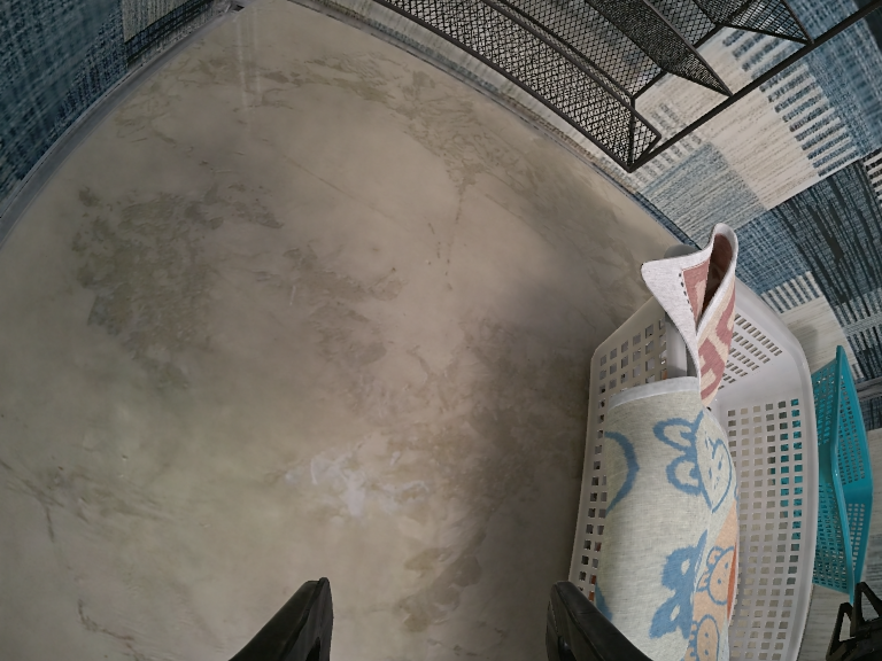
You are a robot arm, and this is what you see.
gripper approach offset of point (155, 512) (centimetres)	6
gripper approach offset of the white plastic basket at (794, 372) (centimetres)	21
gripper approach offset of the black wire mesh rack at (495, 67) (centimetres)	21
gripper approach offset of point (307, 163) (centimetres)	20
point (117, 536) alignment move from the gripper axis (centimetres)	16 to the left, 5 down
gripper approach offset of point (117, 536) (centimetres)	5
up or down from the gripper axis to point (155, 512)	down
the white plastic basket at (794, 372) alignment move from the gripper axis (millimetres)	338 to the right, 32 down
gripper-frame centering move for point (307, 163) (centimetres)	9 to the left, 12 up
